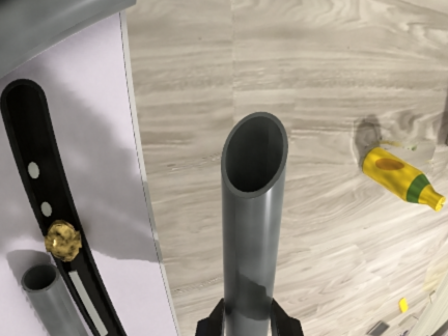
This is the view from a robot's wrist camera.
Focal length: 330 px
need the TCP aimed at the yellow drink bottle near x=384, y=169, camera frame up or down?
Up.
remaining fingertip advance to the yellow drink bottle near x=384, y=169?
365 millimeters.
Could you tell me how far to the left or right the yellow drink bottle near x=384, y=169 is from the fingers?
Right by 246 millimeters.
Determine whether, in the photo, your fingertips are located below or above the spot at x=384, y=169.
Below.
